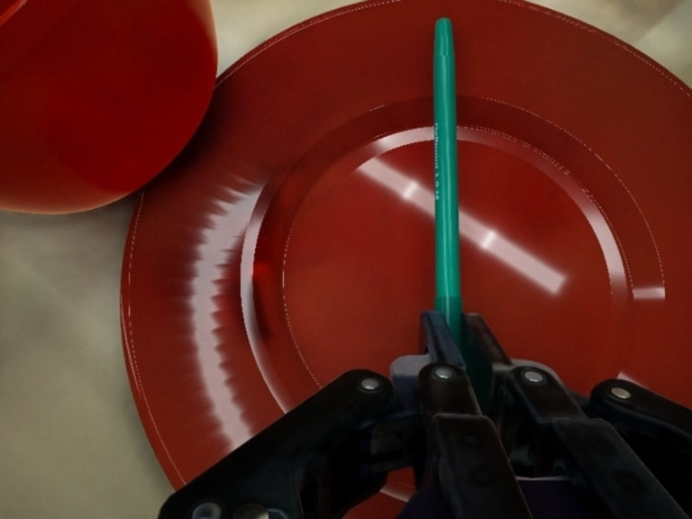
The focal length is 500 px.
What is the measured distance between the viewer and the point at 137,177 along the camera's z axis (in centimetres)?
17.7

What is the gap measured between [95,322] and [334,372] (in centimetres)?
10.2

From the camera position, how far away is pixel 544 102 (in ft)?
0.751

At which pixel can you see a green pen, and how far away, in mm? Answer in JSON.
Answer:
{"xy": [448, 132], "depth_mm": 180}

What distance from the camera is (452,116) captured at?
18.2 centimetres

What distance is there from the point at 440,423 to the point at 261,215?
0.136 m

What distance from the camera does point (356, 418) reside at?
0.104 meters

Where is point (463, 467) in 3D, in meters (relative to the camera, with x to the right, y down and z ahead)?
(0.020, 0.034, 0.083)

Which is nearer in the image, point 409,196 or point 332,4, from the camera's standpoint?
point 409,196

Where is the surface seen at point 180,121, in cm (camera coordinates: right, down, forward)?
(-5.8, -4.8, 17.3)

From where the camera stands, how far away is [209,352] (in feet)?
0.608

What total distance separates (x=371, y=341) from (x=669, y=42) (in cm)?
22.3

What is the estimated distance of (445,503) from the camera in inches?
3.19

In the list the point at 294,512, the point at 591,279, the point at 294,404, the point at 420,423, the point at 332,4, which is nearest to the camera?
the point at 294,512

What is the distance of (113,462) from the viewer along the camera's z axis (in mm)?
191

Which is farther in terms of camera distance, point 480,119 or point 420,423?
point 480,119

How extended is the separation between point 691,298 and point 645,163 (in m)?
0.061

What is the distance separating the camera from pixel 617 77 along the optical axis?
0.736 ft
